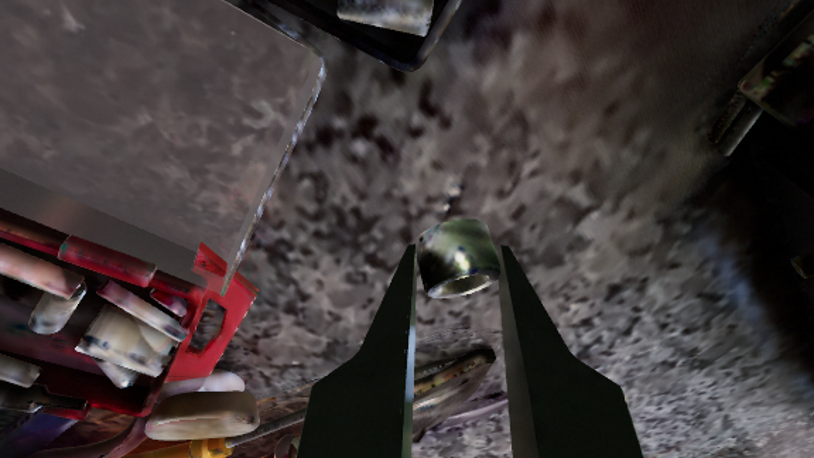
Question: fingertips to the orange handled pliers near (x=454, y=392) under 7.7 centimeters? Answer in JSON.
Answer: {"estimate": false}

